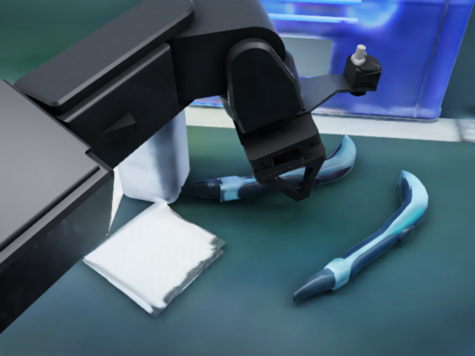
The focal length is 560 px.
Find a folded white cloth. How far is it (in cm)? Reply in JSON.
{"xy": [149, 250], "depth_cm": 53.0}
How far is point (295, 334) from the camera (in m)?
0.47
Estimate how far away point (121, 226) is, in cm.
55.7
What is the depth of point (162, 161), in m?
0.53
